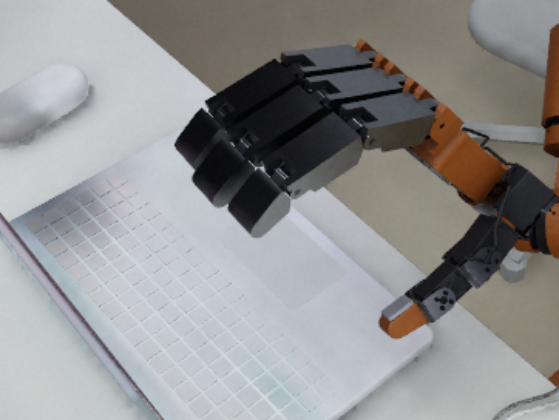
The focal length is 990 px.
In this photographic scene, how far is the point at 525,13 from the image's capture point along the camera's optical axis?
1599mm

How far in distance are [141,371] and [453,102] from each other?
1381 mm

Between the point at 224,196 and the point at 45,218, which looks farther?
the point at 45,218

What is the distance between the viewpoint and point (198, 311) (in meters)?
0.92

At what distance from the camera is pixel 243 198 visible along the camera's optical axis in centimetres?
66.7

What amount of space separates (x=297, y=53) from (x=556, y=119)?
14.23 inches

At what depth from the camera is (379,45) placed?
7.355 ft

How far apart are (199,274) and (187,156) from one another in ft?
0.85

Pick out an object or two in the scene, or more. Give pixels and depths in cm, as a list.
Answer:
- silver open laptop [226, 363]: 88.3 cm

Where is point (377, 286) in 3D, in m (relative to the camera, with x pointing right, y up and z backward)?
(0.093, -0.072, -0.937)

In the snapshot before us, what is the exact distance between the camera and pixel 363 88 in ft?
2.32

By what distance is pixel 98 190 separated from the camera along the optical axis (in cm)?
102.1

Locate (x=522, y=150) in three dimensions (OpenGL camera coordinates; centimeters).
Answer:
(50.3, 12.3, -201.7)

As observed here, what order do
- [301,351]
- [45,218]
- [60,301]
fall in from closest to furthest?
[60,301]
[301,351]
[45,218]

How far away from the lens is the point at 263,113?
69.2 centimetres

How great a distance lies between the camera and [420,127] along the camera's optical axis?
0.70 m

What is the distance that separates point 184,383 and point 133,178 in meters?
0.25
